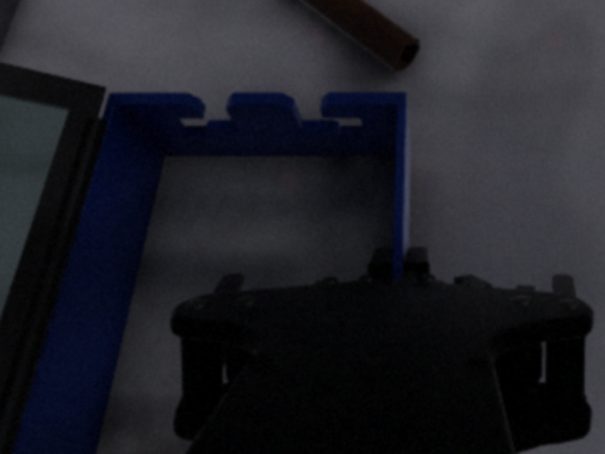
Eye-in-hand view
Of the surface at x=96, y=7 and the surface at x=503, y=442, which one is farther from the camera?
the surface at x=96, y=7
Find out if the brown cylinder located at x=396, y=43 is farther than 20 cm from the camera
yes
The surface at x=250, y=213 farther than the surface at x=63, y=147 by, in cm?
about 3.0 cm
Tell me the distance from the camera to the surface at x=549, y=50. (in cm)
about 24.0 cm
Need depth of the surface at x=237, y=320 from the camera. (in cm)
about 12.3 cm
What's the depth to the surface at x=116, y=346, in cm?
about 21.7 cm
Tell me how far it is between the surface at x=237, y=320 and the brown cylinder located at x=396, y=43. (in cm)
about 16.0 cm
